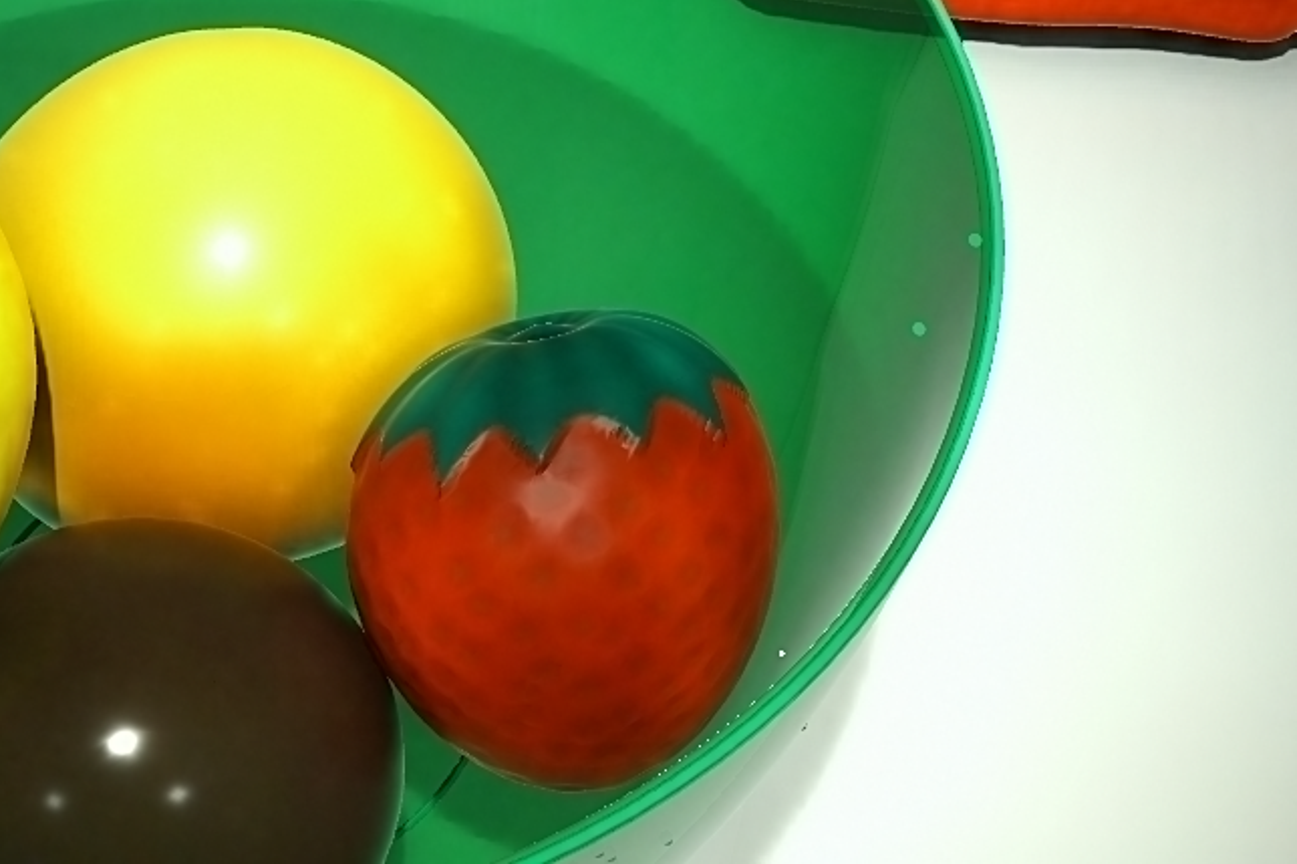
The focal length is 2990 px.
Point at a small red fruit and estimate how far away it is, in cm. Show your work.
Location: (542, 647)
Edges: (544, 314), (584, 793)
Size in the image = √((584 - 544)² + (793 - 314)²) = 481 px
Physical size ≈ 4.6 cm
Depth = focal length × physical size / size in the image = 2990 × 4.6 / 481 = 28.6 cm
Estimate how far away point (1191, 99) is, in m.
0.385
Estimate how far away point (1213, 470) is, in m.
0.351
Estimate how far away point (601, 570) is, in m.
0.274
